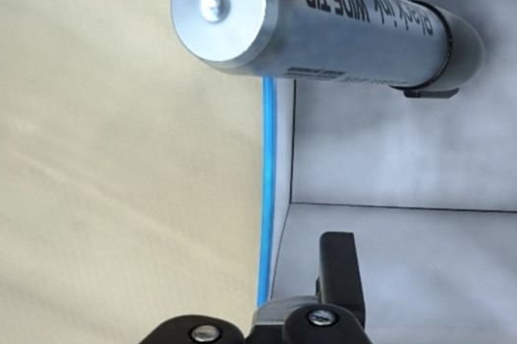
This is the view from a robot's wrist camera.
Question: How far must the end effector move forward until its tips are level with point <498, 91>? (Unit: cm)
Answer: Looks like 9.4 centimeters.

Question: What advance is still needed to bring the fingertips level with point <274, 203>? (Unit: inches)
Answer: About 0.5 inches.

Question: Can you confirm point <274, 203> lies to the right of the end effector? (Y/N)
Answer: N

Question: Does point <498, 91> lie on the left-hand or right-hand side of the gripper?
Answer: My answer: right.

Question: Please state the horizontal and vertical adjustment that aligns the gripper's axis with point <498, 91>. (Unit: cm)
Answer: The gripper should go 2.9 centimeters to the right and 2.0 centimeters up.

